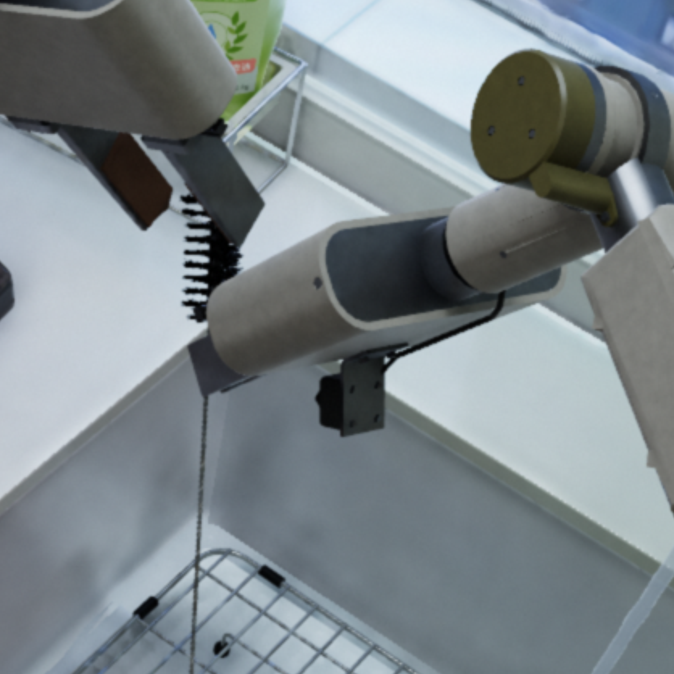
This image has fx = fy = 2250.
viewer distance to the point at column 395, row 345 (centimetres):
103
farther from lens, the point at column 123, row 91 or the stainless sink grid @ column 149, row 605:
stainless sink grid @ column 149, row 605
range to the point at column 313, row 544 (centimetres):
171
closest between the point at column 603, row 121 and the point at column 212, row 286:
point at column 603, row 121
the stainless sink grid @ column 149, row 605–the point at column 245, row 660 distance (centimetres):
9
